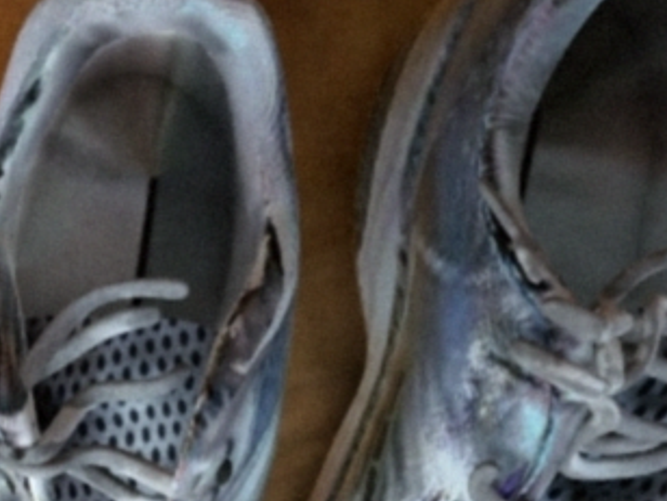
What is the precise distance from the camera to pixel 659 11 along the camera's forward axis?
0.236m

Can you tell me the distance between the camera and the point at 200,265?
0.766 feet

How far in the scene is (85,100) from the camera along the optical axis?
23.2cm

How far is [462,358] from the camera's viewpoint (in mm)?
165

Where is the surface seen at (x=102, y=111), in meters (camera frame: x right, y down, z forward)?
(-0.066, -0.039, 0.232)

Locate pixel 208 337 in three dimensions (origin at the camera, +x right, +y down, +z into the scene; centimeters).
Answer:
(-2.6, 1.8, 16.6)

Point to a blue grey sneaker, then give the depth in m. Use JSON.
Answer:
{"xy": [178, 339], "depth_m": 0.163}

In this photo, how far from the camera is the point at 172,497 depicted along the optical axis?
143 millimetres

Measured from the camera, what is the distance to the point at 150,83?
237 millimetres

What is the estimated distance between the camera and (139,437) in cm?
16.2

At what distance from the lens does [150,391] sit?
14.8 centimetres
